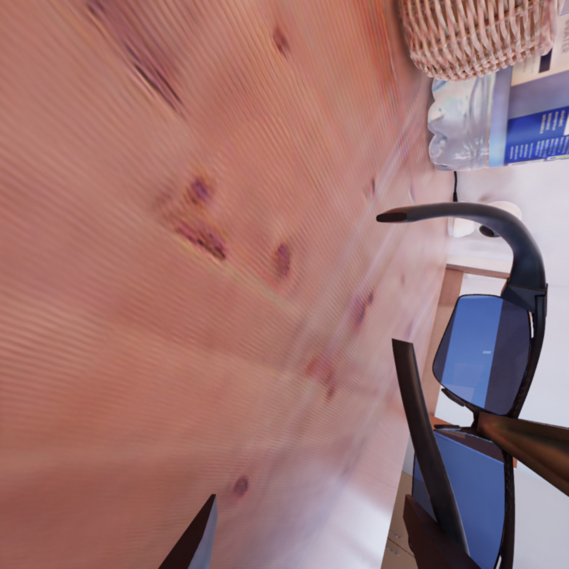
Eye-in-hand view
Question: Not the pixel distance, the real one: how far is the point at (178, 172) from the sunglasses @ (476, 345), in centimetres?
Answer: 18.5

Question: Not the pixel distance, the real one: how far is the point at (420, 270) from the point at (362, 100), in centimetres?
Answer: 30.6

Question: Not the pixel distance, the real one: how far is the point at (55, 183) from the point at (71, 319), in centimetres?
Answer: 4.2

